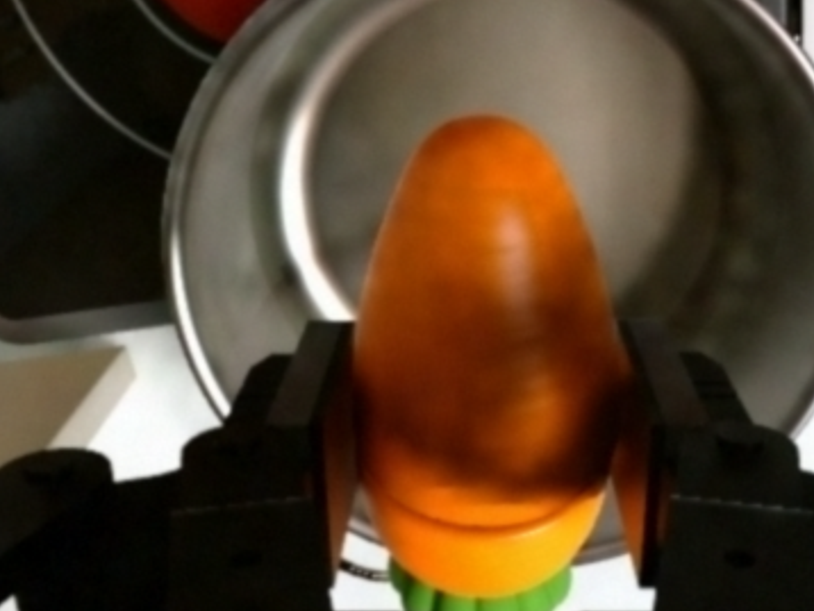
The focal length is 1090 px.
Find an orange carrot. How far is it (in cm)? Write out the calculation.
Location: (462, 407)
Edges: (357, 320), (613, 320)
Size in pixels = 613 - 357 = 256 px
Actual size ≈ 3.1 cm
Distance = focal length × actual size / size in pixels = 1090 × 3.1 / 256 = 13.2 cm
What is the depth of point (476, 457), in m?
0.130
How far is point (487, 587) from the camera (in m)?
0.153
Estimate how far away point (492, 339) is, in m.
0.120
